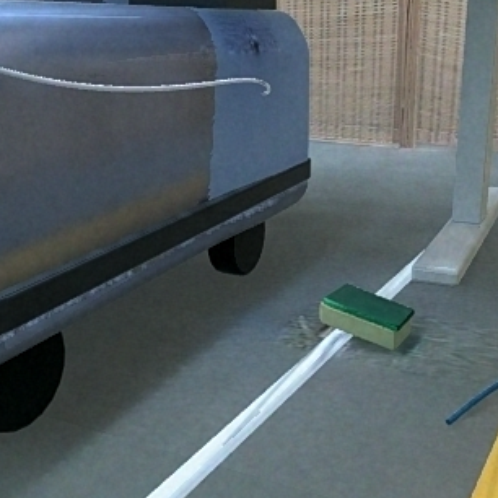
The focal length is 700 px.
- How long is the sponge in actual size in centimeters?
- 11.3 cm
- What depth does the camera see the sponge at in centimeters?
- 85.0 cm
